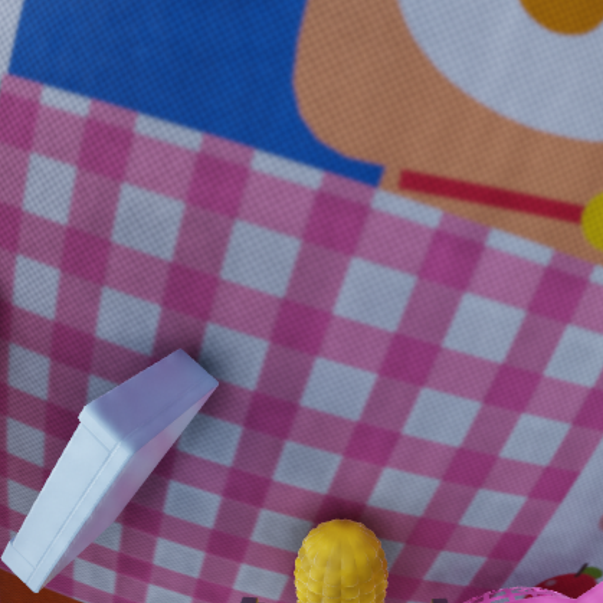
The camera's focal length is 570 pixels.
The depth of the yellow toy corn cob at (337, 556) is 15 centimetres.
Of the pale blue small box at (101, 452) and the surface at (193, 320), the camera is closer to the pale blue small box at (101, 452).
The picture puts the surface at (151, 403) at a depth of 12 centimetres.
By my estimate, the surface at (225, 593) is 19 centimetres from the camera.
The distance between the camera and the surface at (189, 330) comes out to 15 centimetres.
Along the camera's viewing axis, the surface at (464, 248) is 13 centimetres out.
